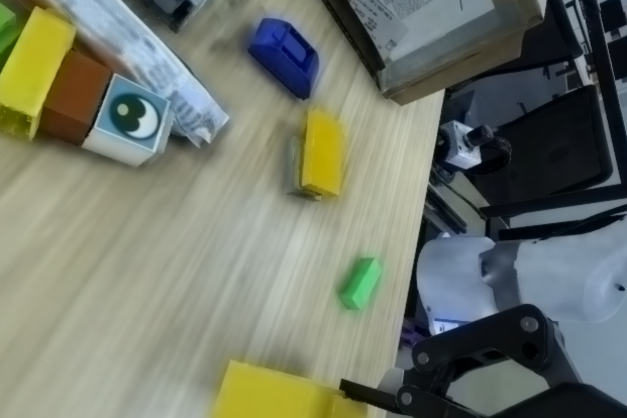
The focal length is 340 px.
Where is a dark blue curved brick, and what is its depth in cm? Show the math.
Pixel: (294, 54)
Edge pixels: (257, 27), (315, 80)
Apparent span = √((315 - 257)² + (80 - 27)²) = 79 px
Actual span ≈ 6.0 cm
Depth = focal length · actual span / apparent span = 340 · 6.0 / 79 = 25.8 cm
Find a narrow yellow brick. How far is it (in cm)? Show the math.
Pixel: (11, 114)
Edge pixels: (4, 132), (55, 11)
Apparent span = √((55 - 4)² + (132 - 11)²) = 131 px
Actual span ≈ 6.1 cm
Depth = focal length · actual span / apparent span = 340 · 6.1 / 131 = 15.8 cm
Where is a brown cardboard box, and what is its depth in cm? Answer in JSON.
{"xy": [431, 1], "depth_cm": 30.2}
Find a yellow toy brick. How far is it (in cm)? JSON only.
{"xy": [317, 153], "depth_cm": 25.8}
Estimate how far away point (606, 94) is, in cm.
69.4
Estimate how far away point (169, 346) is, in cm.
19.1
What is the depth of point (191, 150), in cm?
22.0
